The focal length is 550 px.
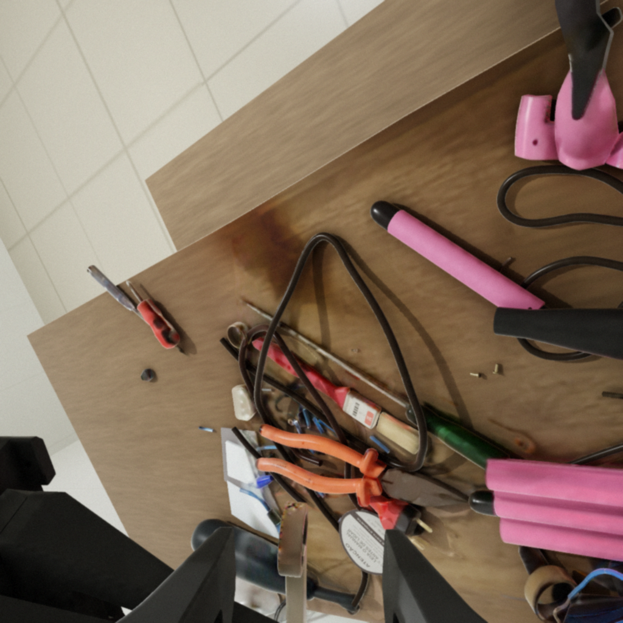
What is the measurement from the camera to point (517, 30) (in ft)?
1.294

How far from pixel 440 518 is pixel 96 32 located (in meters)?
1.718

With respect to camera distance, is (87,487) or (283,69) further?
(87,487)

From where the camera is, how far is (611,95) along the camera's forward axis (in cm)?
27.3

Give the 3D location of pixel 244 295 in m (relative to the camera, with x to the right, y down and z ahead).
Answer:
(-0.065, -0.016, 0.539)

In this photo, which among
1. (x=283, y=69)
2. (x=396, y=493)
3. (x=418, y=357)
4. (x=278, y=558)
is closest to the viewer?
(x=278, y=558)

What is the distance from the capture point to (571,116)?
28.0 cm

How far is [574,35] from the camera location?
266mm

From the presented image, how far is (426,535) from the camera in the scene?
508 millimetres

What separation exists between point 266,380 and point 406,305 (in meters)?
0.190

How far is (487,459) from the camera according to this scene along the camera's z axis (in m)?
0.412

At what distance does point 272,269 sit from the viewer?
1.651 feet

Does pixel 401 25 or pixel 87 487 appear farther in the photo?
pixel 87 487

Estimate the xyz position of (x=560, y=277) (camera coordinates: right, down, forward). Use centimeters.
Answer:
(15.9, -2.2, 35.1)

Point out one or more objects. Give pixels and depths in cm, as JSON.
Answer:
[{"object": "pink ridged block", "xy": [581, 497], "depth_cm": 37.1}, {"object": "paintbrush", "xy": [346, 399], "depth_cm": 49.2}, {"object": "black power cord", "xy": [407, 382], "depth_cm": 42.3}, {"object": "green handled screwdriver", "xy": [458, 435], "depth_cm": 42.4}, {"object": "orange pliers", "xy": [370, 487], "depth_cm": 48.9}]

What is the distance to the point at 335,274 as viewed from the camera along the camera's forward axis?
46.0 centimetres

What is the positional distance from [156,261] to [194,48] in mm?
718

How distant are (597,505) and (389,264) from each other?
0.221 meters
